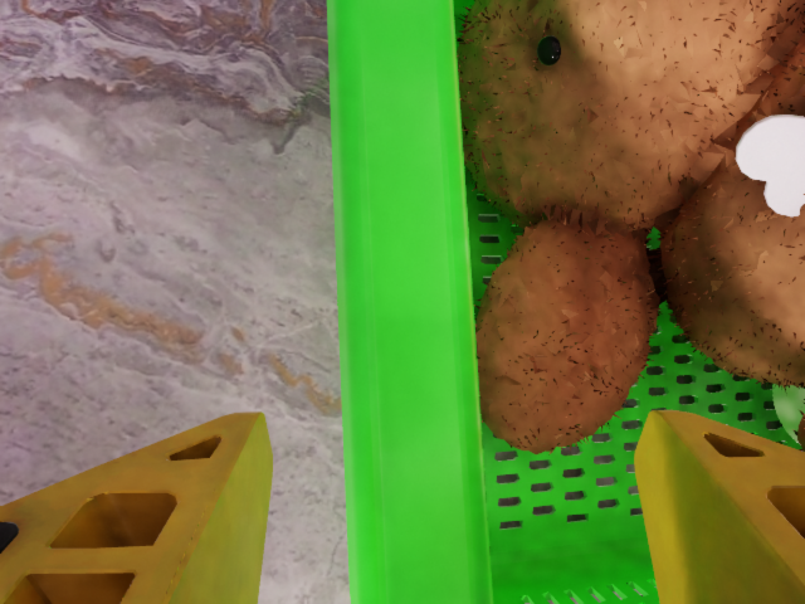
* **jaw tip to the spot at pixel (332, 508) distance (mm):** 120
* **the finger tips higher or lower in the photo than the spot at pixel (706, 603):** higher
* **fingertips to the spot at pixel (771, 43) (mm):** 130
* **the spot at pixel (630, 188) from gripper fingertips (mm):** 100
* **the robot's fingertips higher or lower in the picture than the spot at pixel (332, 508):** higher
